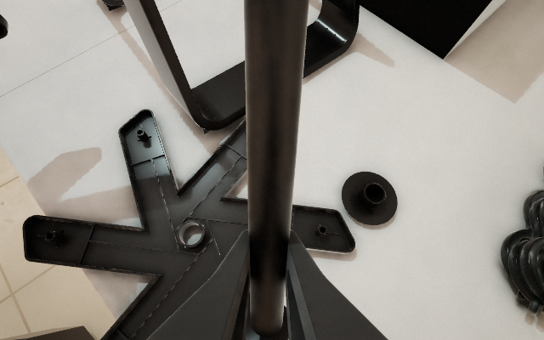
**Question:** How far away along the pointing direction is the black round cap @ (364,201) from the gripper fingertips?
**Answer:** 106 mm

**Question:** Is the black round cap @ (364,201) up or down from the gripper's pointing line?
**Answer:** Down

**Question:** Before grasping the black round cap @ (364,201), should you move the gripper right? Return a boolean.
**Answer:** True

